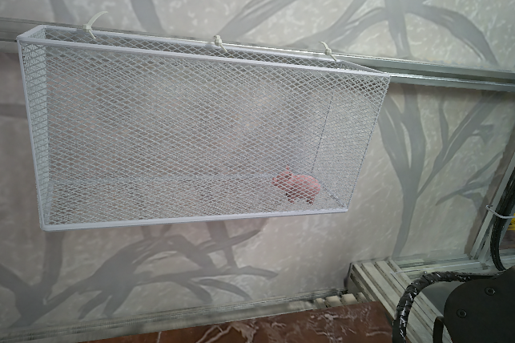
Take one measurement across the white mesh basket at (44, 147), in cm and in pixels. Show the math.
Physical size ≈ 19.6 cm
Opposite edges: (202, 43), (214, 221)
Size in the image = sqrt((214 - 202)^2 + (221 - 43)^2) = 178 px
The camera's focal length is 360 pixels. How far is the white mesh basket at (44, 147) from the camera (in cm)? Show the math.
Depth = focal length * physical size / size in the image = 360 * 19.6 / 178 = 39.6 cm
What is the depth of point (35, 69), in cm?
31.2
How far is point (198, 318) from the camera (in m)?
0.57
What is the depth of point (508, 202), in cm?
66.7
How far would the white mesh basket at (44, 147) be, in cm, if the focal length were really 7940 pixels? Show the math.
Depth = focal length * physical size / size in the image = 7940 * 19.6 / 178 = 874.3 cm
